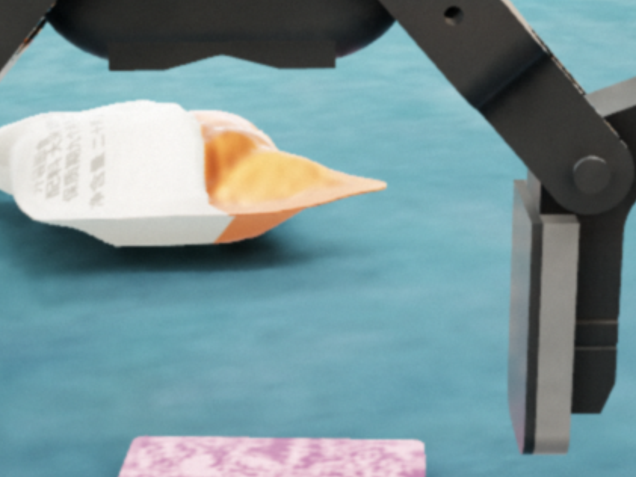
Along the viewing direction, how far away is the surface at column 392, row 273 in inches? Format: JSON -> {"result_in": 15.8}
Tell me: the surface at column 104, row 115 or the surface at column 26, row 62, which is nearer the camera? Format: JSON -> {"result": "surface at column 104, row 115"}
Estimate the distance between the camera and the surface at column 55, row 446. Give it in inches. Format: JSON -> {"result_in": 12.2}
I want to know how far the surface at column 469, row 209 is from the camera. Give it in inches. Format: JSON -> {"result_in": 17.8}
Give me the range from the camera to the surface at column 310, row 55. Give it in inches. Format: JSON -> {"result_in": 8.2}
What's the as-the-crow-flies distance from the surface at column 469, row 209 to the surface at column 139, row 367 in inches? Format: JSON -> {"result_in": 5.5}
